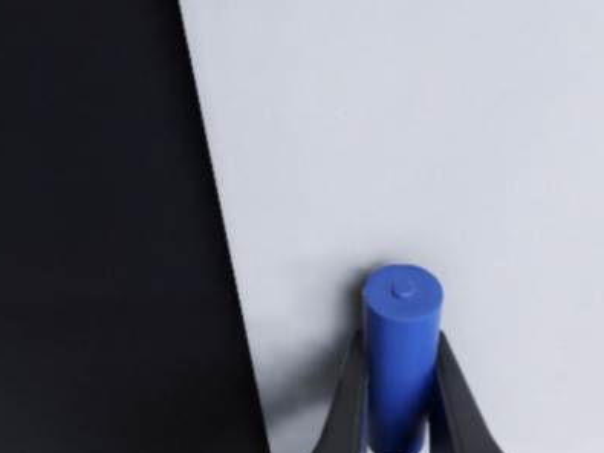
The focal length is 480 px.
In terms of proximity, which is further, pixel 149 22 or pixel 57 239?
pixel 57 239

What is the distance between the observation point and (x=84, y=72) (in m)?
0.089

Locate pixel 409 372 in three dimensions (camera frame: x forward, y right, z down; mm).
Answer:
(88, 21, 28)

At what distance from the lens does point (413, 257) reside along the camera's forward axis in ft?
0.314

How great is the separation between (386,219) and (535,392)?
69 mm

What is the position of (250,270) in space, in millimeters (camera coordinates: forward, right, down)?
(102, -10, 9)

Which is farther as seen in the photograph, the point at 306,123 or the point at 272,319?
the point at 272,319

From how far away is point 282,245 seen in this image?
0.098 meters

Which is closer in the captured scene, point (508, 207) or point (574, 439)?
point (508, 207)

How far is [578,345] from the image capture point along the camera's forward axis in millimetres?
106

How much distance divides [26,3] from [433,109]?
6.7 centimetres

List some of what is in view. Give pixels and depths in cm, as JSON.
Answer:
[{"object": "thin blue rod", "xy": [389, 322], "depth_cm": 8.1}]

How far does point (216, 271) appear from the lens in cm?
11.4

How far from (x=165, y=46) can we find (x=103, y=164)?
0.028m

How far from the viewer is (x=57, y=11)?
3.28 inches

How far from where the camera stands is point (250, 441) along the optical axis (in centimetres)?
15.6

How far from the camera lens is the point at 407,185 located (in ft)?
0.282

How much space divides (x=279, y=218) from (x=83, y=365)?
0.263ft
